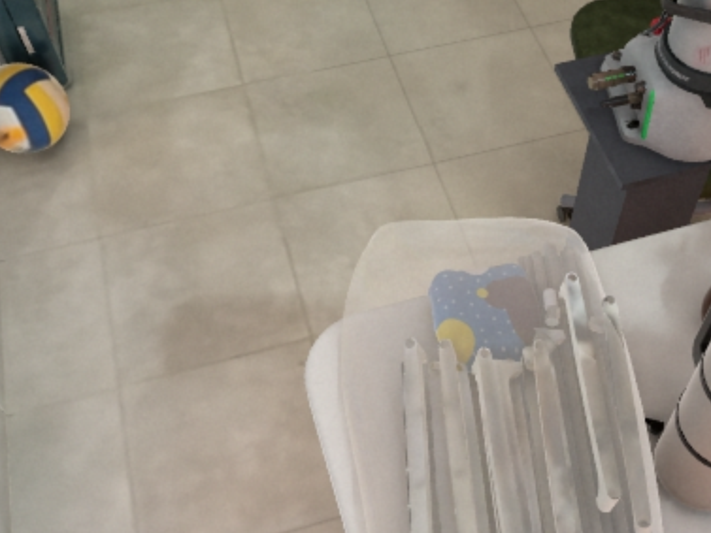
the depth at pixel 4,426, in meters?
1.832
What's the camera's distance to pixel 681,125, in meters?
1.138
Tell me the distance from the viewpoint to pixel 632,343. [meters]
1.036
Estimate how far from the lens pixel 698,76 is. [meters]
1.070
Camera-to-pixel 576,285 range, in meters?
0.991
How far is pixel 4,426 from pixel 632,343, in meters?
1.299
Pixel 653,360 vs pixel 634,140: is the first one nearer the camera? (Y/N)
Y
